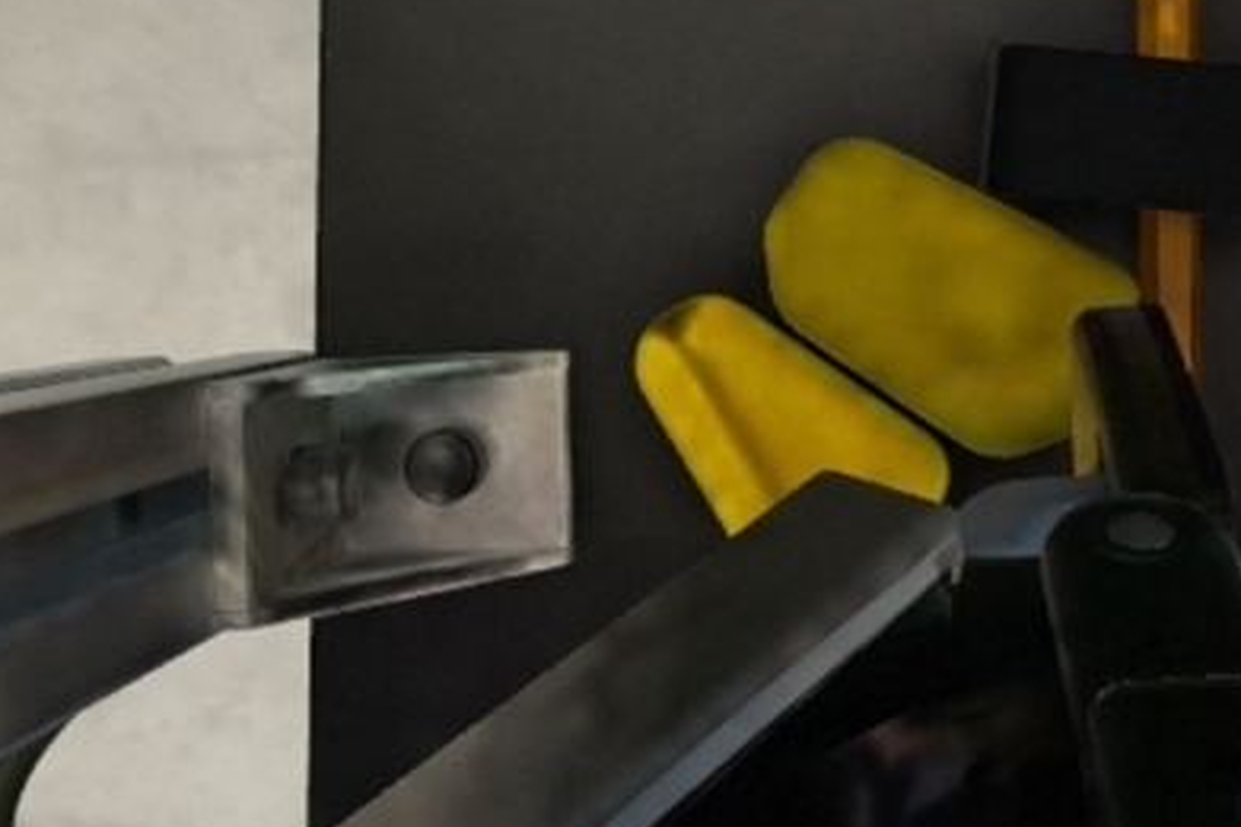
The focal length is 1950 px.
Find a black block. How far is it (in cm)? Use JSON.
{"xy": [1140, 157], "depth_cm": 22.8}
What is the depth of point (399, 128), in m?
0.241
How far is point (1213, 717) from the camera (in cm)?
9.6
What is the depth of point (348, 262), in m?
0.241
